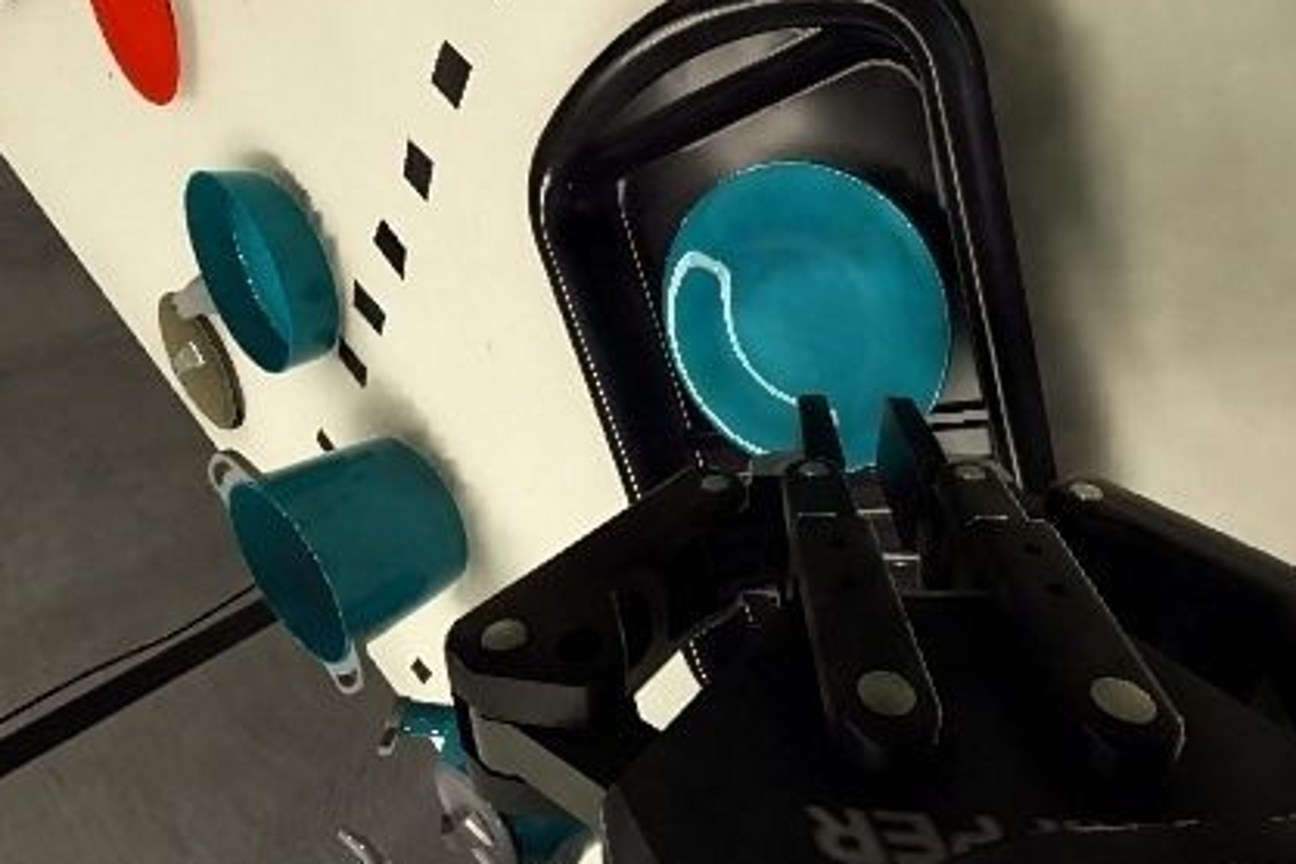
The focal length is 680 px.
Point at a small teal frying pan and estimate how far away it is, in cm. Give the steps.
Location: (234, 212)
Endpoints: (254, 170), (254, 366)
Size in pixels = 366 - 170 = 196 px
Actual size ≈ 11.9 cm
Depth = focal length * actual size / size in pixels = 680 * 11.9 / 196 = 41.3 cm
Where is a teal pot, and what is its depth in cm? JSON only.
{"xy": [312, 564], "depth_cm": 42.8}
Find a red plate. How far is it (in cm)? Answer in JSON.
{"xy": [147, 10], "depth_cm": 37.8}
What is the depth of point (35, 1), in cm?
46.5
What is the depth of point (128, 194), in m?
0.499
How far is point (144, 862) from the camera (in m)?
0.753
